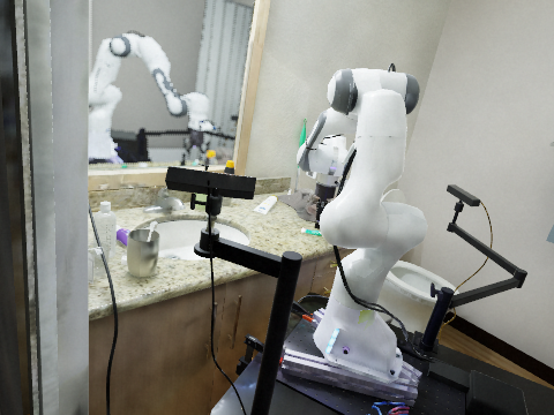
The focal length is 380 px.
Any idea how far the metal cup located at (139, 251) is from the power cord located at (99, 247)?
~0.09 meters
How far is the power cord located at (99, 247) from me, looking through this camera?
It's 0.95 meters away.
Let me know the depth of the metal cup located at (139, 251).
It's 0.98 meters away.
